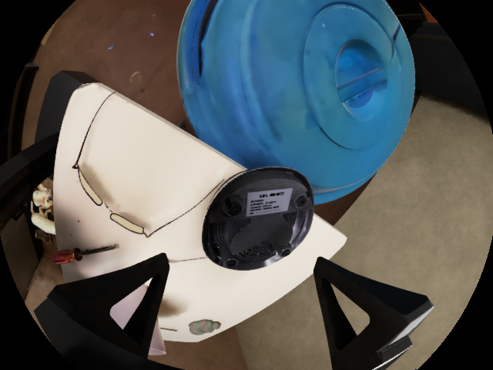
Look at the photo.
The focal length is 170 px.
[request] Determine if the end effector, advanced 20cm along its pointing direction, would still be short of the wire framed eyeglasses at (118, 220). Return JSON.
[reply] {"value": false}
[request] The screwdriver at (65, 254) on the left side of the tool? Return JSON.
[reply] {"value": true}
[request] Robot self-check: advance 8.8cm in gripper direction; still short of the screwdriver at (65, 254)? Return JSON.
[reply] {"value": false}
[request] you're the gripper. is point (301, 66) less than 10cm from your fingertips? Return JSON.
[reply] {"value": false}
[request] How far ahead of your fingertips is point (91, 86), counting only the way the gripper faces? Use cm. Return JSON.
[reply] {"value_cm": 5.4}
